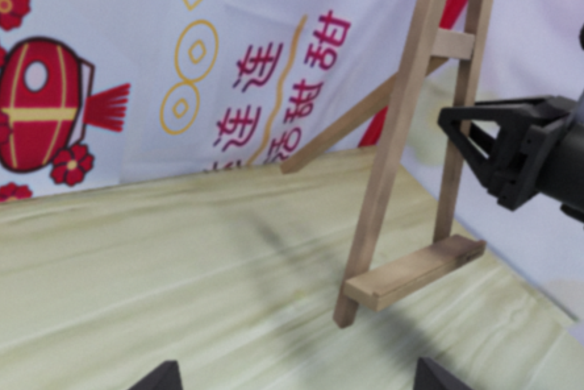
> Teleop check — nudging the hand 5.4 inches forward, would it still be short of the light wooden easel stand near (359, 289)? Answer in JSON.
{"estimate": true}
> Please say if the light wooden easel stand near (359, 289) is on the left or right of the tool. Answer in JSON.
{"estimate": "right"}
